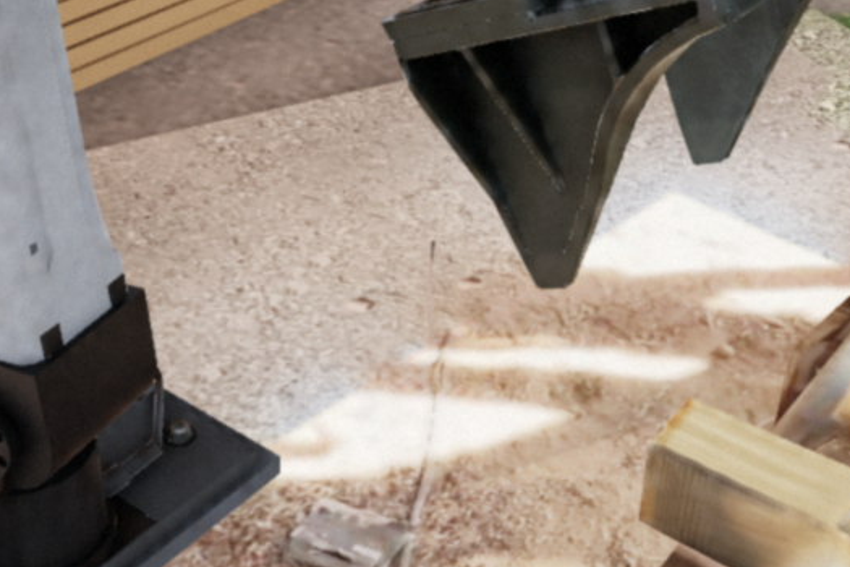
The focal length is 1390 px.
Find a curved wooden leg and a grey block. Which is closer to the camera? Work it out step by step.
Curved wooden leg: pixel (706, 464), depth ≈ 68.5 cm
Grey block: pixel (360, 549), depth ≈ 166.1 cm
Compare the depths: 68.5 < 166.1
Answer: curved wooden leg
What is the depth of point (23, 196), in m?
0.516
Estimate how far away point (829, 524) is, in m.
0.656
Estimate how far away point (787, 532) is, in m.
0.666
